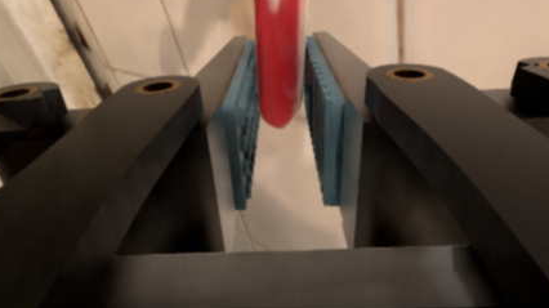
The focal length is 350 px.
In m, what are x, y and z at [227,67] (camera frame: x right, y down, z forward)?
(-0.010, -0.019, 0.075)

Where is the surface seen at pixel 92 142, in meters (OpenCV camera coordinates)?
(-0.017, -0.001, 0.032)

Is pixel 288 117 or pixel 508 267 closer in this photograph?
pixel 508 267

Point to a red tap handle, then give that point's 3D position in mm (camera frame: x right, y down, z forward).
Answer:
(285, 18), at (3, -33, 85)

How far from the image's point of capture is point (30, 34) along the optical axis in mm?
317

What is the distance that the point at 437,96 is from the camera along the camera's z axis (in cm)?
3.8

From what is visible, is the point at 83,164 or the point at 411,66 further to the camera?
the point at 411,66

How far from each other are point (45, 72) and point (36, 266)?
39.1 centimetres

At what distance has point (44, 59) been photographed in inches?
12.99

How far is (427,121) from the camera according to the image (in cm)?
3.2

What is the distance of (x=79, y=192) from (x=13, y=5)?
1.239 feet

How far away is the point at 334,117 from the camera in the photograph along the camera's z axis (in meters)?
0.058

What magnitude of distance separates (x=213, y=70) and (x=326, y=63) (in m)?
0.025

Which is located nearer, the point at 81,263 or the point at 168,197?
the point at 81,263

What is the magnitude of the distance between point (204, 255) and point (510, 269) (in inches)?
0.76

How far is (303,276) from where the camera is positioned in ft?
0.079

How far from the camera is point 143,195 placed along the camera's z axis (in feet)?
0.100

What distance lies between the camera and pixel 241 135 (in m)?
0.062
